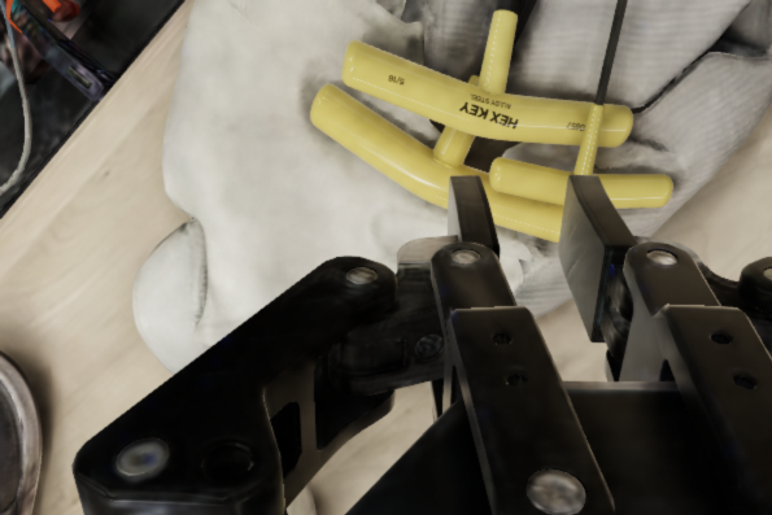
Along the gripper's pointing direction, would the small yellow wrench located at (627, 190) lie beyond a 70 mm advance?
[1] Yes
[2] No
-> [1] Yes
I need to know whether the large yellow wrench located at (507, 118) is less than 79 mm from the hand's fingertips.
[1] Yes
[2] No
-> [2] No
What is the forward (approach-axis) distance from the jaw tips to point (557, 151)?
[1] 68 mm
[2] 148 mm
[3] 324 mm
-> [2] 148 mm
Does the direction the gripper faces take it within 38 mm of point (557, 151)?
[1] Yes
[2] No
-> [2] No
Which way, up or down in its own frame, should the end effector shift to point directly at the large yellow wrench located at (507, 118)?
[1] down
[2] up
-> [1] down
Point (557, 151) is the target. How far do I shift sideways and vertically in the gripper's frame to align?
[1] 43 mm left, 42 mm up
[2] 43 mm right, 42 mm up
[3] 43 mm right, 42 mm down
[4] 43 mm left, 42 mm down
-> [3] 43 mm right, 42 mm down
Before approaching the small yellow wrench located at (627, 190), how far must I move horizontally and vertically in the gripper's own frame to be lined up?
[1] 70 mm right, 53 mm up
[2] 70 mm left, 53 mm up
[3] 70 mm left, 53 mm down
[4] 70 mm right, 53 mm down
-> [4] 70 mm right, 53 mm down
